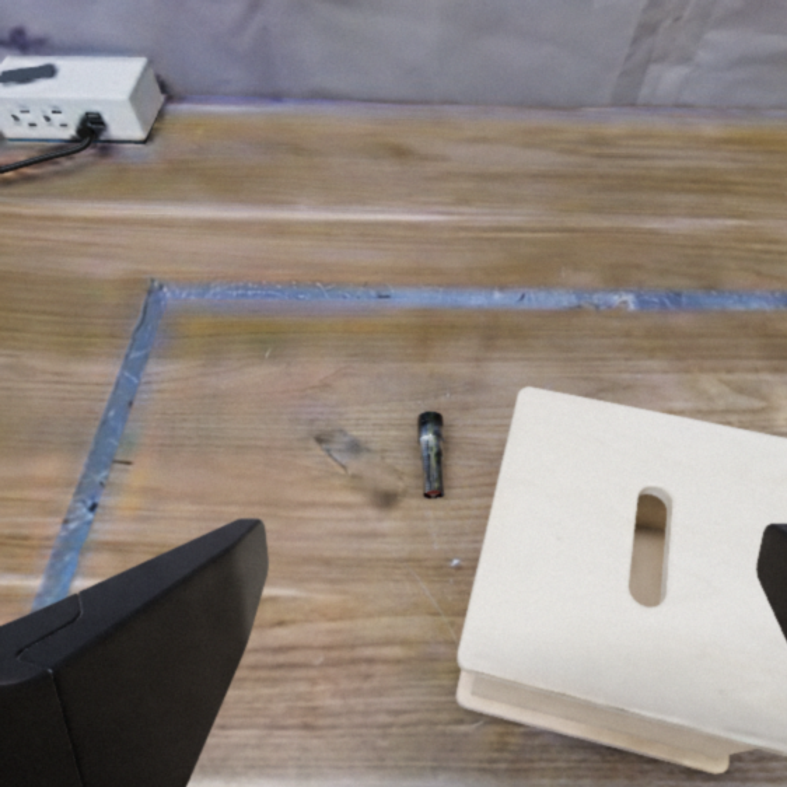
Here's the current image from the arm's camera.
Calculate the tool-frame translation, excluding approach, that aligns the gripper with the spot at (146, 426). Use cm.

To center the spot at (146, 426) on the tool axis, the gripper moves 23.0 centimetres to the left and 8.8 centimetres down.

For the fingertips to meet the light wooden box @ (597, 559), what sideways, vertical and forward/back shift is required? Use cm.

Travel 5.5 centimetres to the right, 9.1 centimetres down and 15.0 centimetres forward.

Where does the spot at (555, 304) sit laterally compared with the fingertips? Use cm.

Best guess: 7.3 centimetres to the right.

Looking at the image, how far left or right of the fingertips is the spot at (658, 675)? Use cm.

Something like 7.5 centimetres to the right.

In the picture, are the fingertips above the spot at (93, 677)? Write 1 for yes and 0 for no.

1.

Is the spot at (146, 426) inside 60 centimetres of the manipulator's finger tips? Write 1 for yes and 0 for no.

1

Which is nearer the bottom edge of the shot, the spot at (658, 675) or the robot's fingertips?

The spot at (658, 675) is nearer the bottom of the shot than the robot's fingertips.

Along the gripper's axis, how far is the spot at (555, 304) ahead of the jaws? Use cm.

It's 42.1 centimetres.

